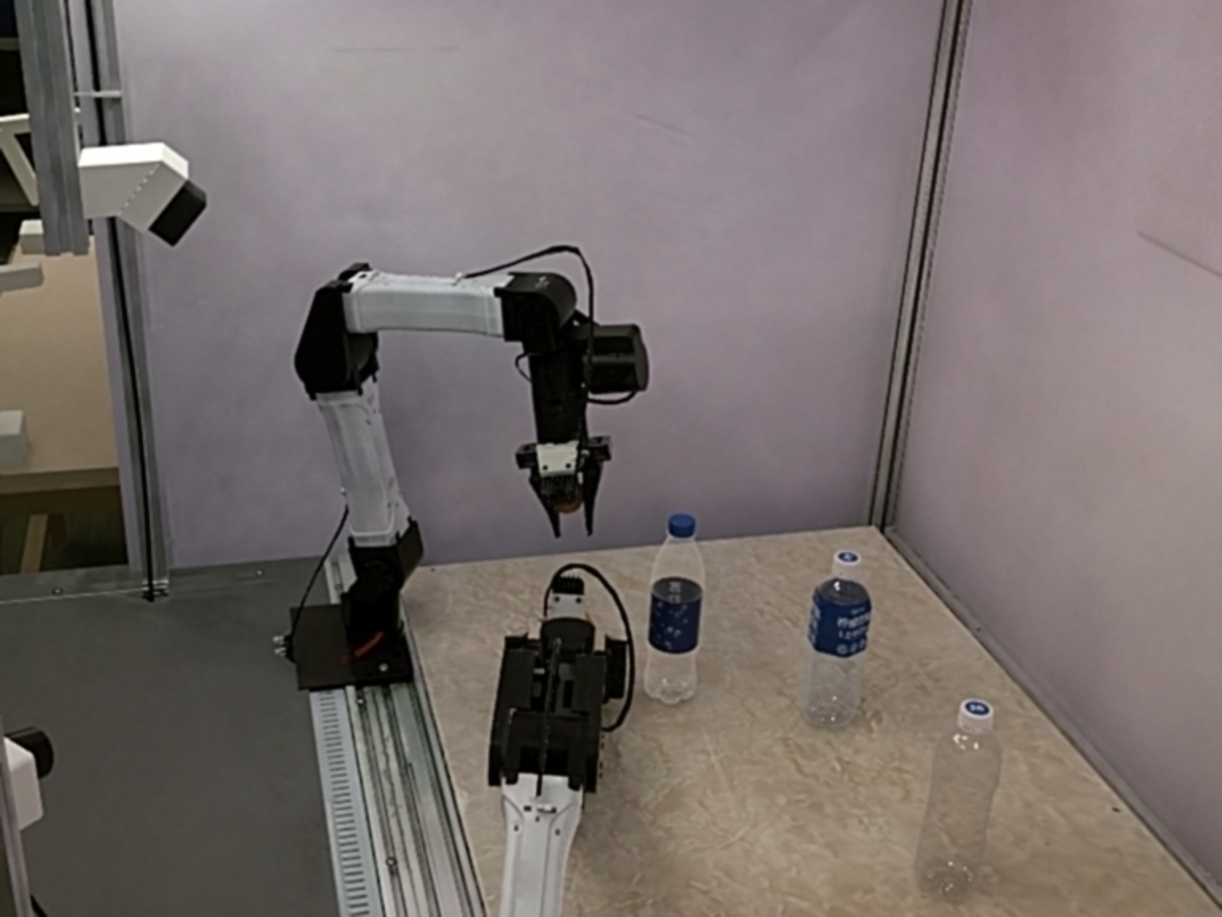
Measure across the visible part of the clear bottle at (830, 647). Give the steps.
Real size: about 6.5 cm
Edge pixels: (806, 644), (865, 652)
Apparent size = sqrt((865 - 806)^2 + (652 - 644)^2) = 60 px
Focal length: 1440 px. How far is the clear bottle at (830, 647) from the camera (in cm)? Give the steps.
Depth = focal length * real size / apparent size = 1440 * 6.5 / 60 = 156.0 cm
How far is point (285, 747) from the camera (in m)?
1.557
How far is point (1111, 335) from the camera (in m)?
1.578
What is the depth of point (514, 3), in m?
1.691
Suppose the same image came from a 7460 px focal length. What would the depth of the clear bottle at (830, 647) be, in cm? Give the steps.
Depth = focal length * real size / apparent size = 7460 * 6.5 / 60 = 808.2 cm
